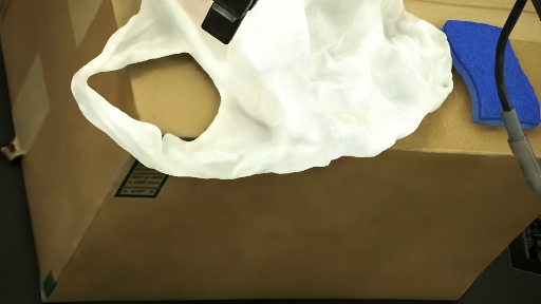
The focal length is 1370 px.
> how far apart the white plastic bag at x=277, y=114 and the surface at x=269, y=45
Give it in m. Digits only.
0.079
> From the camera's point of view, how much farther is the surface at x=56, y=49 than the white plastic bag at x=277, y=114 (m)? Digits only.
0.170
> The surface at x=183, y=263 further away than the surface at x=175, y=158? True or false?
true
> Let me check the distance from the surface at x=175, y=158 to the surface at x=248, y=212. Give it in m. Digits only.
0.162
